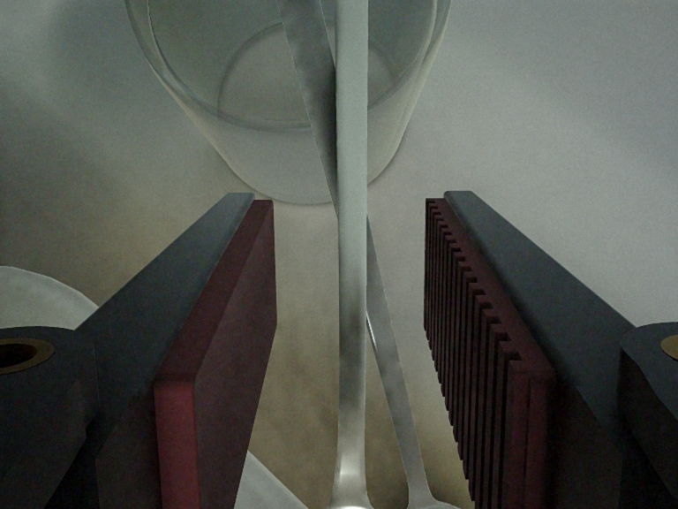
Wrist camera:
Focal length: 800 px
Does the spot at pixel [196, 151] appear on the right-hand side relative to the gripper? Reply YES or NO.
NO

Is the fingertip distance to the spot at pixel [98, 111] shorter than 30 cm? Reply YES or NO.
YES

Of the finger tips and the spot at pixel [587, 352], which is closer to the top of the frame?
the finger tips

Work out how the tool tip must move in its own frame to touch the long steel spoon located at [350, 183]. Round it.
right: 0 cm / up: 1 cm / forward: 5 cm

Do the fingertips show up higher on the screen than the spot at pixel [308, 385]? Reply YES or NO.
YES

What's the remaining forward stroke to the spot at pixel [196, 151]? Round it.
~17 cm

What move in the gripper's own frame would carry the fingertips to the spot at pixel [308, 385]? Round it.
left: 1 cm / down: 8 cm / forward: 14 cm

